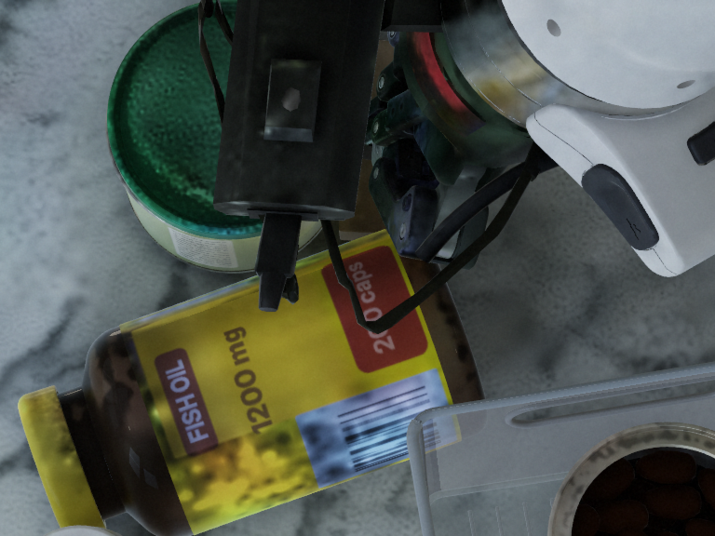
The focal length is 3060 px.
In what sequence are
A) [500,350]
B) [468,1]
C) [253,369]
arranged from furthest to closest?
1. [500,350]
2. [253,369]
3. [468,1]

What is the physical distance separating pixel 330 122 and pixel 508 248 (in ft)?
0.832

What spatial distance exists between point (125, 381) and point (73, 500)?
47 mm

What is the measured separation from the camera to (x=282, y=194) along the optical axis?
90.6cm

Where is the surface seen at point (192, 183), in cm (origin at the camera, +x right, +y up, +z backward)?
(-5.9, 3.0, -109.1)

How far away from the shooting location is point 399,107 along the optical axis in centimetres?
103.3

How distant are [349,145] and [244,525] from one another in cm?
25.7

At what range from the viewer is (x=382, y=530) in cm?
112.9

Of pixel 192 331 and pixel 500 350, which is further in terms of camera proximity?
pixel 500 350

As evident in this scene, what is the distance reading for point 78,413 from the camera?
3.537 feet

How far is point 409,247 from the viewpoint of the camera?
1.014 meters

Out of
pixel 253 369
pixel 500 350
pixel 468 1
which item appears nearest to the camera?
pixel 468 1

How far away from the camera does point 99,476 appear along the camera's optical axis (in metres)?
1.075

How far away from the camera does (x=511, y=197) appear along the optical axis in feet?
3.106

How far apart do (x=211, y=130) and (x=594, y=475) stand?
0.184m

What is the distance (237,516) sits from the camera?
1090 millimetres

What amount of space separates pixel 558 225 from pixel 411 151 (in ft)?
0.366

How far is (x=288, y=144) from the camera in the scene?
0.910 metres

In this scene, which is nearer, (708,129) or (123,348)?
(708,129)

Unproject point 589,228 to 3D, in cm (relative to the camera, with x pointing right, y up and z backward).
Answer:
(8.8, 1.5, -115.4)

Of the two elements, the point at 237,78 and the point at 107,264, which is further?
the point at 107,264

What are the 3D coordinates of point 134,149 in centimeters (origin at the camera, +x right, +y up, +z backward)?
(-8.0, 4.2, -109.4)

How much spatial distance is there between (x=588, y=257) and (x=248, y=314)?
15.0 centimetres
